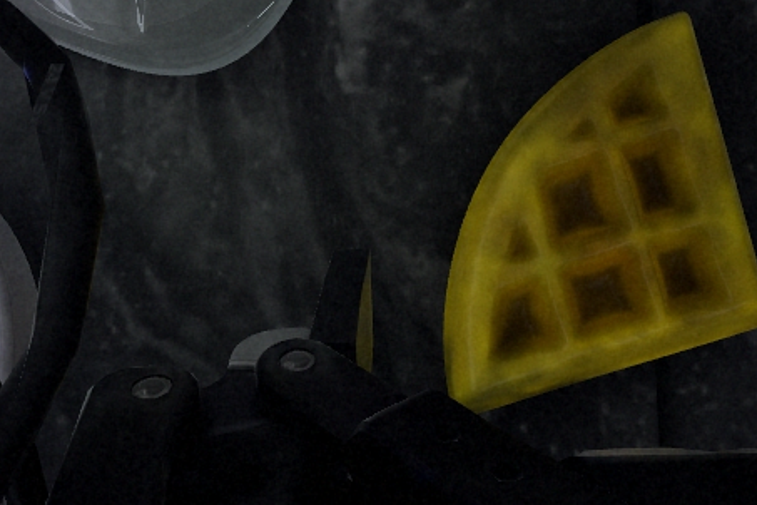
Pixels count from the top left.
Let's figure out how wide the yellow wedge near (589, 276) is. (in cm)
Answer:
6.9
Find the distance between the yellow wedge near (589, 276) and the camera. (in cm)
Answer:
20.6
